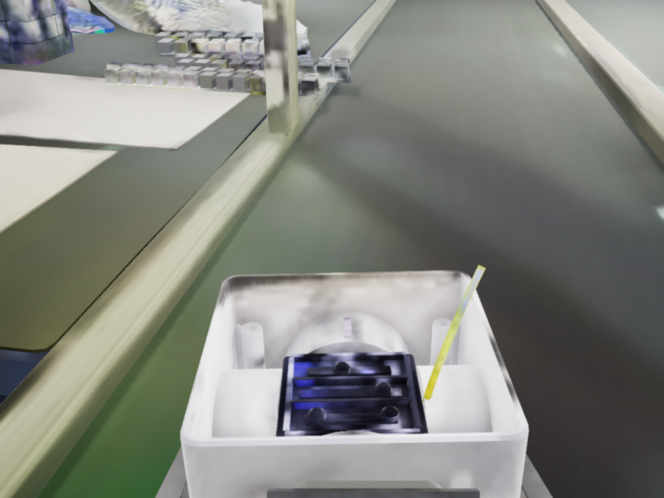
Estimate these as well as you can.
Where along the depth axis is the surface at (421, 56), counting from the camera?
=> 127.2 centimetres
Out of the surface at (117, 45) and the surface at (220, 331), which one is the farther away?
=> the surface at (117, 45)
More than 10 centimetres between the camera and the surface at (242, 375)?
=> yep
